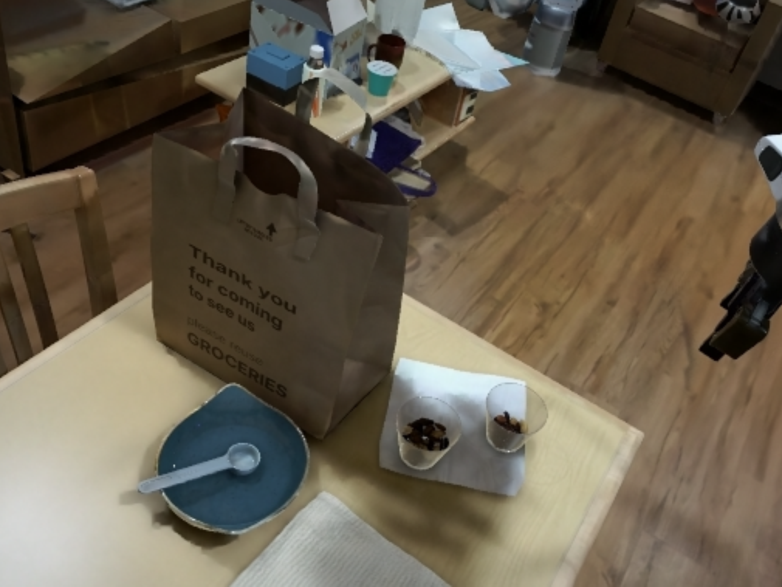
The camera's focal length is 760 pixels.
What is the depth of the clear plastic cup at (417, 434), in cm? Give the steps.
Real size ~ 9.3 cm
Endpoints: (399, 453), (448, 404)
Apparent size = sqrt((448 - 399)**2 + (453 - 404)**2) = 69 px
Depth = focal length * real size / apparent size = 760 * 9.3 / 69 = 102.4 cm
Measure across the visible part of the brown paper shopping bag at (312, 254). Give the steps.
Real size ~ 33.9 cm
Endpoints: (150, 251), (406, 256)
Apparent size = sqrt((406 - 150)**2 + (256 - 251)**2) = 256 px
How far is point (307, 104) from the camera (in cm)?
95.6
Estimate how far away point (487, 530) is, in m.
0.984
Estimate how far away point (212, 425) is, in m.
1.000
